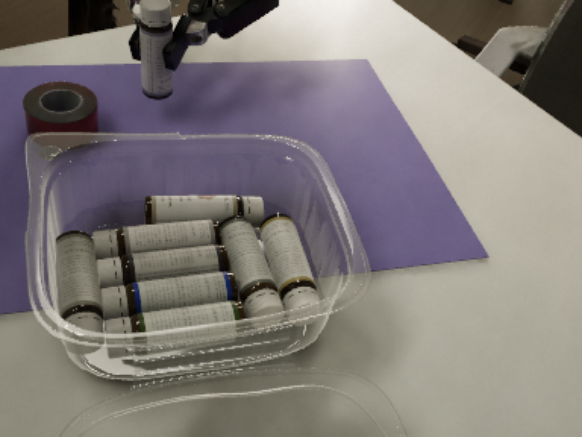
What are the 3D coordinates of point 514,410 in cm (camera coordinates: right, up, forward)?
(13.1, -11.3, 42.5)

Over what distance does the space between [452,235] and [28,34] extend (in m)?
1.75

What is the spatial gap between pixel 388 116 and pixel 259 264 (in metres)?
0.24

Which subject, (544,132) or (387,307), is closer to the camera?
(387,307)

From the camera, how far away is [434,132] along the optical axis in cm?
62.0

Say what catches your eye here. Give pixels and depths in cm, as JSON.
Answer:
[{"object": "small white bottle", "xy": [156, 35], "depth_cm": 51.9}]

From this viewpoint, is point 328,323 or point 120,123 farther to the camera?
point 120,123

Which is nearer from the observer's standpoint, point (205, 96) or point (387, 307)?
point (387, 307)

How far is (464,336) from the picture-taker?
0.46 m

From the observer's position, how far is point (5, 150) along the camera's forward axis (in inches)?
20.69

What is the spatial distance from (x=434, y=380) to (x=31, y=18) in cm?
190.8

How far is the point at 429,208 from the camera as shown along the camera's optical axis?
54.4 centimetres

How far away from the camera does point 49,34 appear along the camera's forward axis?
2.00m

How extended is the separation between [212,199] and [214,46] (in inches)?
9.46

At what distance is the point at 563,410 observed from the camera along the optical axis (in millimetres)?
430

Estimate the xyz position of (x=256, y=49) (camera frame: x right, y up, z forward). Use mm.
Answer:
(-31, 156, 677)

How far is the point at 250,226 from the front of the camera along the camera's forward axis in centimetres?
47.1

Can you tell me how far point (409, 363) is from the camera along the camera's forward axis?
17.32 inches
